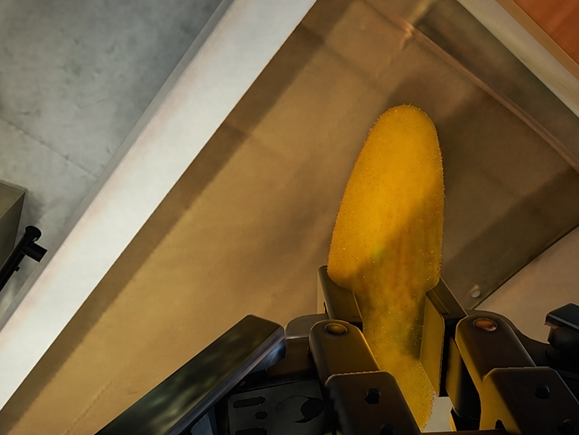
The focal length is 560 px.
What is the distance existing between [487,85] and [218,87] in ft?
0.356

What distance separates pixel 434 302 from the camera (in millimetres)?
141

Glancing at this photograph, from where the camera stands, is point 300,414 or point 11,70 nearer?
point 300,414

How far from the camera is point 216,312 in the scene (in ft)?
0.743

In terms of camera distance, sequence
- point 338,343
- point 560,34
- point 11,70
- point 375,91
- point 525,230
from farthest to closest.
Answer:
point 11,70 > point 525,230 > point 375,91 > point 338,343 > point 560,34

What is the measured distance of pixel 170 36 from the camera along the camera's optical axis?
634 millimetres

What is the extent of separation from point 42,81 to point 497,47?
0.610m

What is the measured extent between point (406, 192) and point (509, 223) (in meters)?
0.104

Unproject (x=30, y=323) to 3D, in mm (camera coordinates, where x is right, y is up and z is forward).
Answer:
(-61, -25, 132)

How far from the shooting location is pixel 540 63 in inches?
5.38

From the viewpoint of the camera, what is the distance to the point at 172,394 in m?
0.096

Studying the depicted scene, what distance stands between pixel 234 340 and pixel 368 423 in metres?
0.034

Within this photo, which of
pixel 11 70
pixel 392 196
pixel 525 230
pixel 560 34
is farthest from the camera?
pixel 11 70

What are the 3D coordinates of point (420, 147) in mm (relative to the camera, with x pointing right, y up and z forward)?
(33, 17, 139)

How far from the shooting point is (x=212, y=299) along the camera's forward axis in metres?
0.222

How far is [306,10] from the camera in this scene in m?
0.099

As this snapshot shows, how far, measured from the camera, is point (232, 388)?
11.2cm

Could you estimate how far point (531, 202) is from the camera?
0.218 meters

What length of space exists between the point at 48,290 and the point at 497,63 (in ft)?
0.468

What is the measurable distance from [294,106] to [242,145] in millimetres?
22

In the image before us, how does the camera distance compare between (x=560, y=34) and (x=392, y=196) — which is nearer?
(x=560, y=34)

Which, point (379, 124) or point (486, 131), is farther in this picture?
point (486, 131)

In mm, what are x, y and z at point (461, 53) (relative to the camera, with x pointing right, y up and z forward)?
(53, 50, 170)
